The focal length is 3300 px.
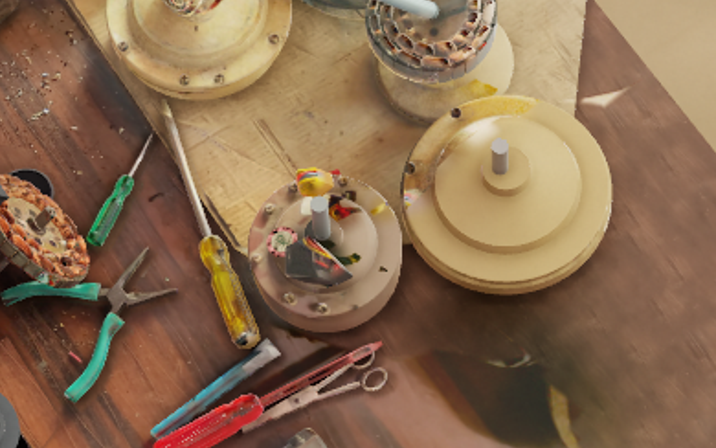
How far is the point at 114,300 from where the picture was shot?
122.43 inches

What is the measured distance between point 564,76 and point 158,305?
45.5 centimetres

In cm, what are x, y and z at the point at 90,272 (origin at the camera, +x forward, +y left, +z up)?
(313.6, 25.3, -4.6)

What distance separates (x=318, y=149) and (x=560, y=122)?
236mm

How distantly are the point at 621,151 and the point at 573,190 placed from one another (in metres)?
0.100

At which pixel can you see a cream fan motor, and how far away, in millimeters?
(527, 179), 3071 millimeters

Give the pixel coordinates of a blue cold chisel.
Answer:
(250,360)

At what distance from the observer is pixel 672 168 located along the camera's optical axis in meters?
3.160

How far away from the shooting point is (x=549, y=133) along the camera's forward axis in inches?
122.78

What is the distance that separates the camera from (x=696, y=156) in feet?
10.380

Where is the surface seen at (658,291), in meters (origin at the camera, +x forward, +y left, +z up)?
(3.105, -0.283, -0.063)

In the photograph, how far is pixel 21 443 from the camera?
3.624 metres

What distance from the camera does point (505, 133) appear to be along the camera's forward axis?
311.4 cm

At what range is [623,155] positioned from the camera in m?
3.168

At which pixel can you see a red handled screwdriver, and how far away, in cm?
(206, 428), 303.3 cm

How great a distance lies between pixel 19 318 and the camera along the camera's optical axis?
311.8 cm

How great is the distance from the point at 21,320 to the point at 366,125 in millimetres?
381

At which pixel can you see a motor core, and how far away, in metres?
(44, 252), 3.054 metres

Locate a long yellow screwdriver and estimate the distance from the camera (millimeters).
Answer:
(226, 292), 3095 millimeters
